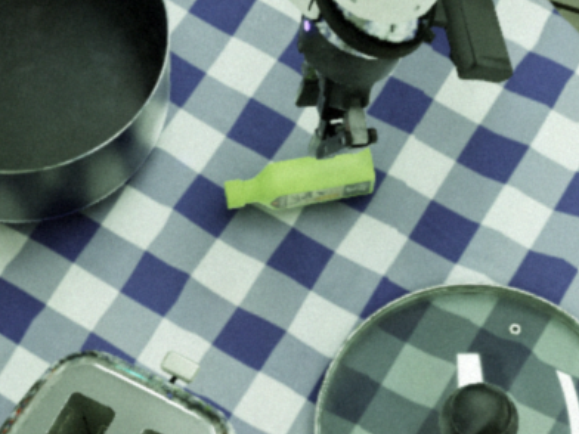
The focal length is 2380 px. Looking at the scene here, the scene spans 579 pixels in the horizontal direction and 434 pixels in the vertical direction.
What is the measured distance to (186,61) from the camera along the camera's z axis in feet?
6.444

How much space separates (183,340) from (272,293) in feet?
0.263

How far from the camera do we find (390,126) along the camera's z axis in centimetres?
194.2

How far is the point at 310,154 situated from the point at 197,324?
166 millimetres

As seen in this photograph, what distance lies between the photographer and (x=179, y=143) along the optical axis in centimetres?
193.1

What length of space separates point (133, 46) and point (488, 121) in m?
0.298

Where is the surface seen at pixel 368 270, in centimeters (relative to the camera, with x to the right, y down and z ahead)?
(6.3, 4.3, 188.5)

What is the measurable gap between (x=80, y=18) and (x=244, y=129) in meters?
0.169

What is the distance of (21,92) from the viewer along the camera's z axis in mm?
1944

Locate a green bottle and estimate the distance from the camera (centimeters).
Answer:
(291, 186), 187.3 centimeters

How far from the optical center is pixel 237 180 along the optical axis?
6.187ft

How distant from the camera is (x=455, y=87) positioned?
1.959m

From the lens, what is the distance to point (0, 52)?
196.0 cm

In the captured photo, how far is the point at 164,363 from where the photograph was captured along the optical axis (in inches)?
66.59

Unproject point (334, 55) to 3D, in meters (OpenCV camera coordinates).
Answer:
(0.032, -0.114, 1.677)

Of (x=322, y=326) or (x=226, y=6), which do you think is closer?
(x=322, y=326)

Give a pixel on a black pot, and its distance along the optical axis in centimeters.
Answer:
(34,92), 194.5 centimeters
